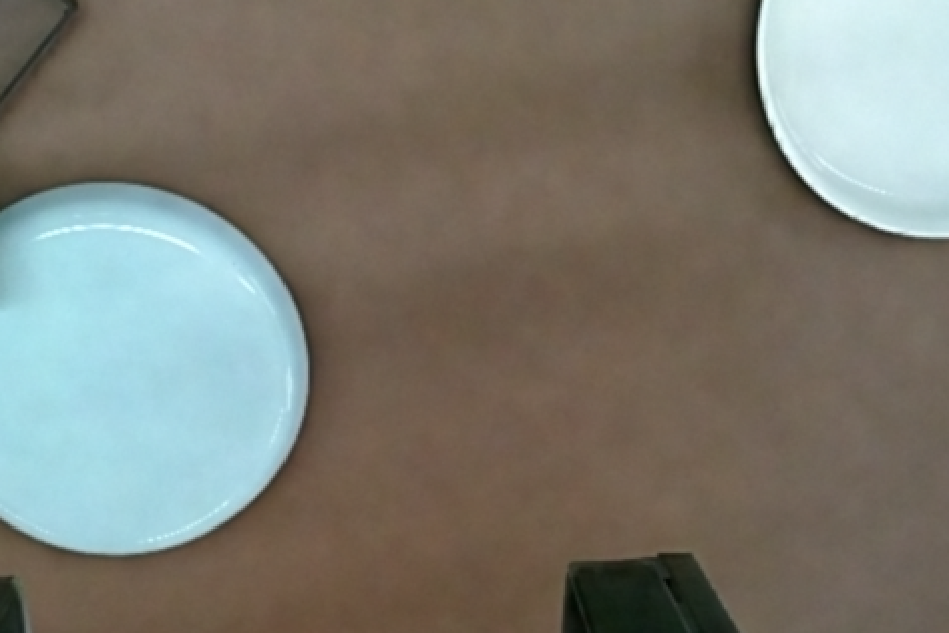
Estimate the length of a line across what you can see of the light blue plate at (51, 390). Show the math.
Real span: about 17.6 cm
Edges: (28, 534), (202, 207)
Span in pixels = sqrt((202 - 28)^2 + (534 - 207)^2) = 370 px
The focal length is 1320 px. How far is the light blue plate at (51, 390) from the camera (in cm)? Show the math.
Distance from the camera = focal length * real span / span in pixels = 1320 * 17.6 / 370 = 62.8 cm
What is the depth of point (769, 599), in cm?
67.0
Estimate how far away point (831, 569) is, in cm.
66.5
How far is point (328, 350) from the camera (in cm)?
62.4
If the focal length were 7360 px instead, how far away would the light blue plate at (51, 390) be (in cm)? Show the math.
Distance from the camera = focal length * real span / span in pixels = 7360 * 17.6 / 370 = 350.1 cm
